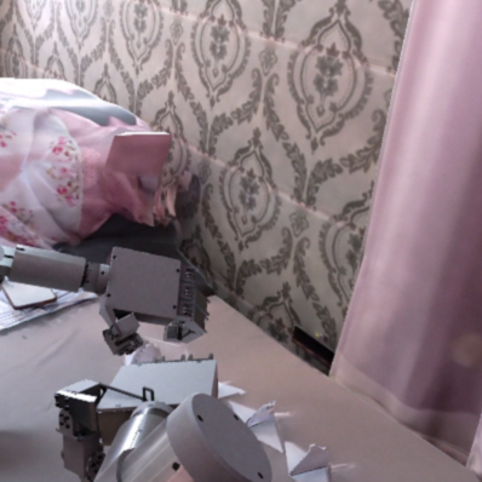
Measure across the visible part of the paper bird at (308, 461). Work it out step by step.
Actual span ≈ 6.5 cm
Opposite edges: (287, 461), (329, 461)
Apparent span = 329 - 287 = 42 px
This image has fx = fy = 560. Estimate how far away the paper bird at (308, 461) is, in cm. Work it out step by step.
Depth = focal length · actual span / apparent span = 560 · 6.5 / 42 = 86.7 cm
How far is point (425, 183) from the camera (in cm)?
87.5
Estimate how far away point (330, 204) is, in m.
1.19
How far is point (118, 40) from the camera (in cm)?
165.7
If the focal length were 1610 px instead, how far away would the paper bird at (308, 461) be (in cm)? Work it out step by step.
Depth = focal length · actual span / apparent span = 1610 · 6.5 / 42 = 249.2 cm
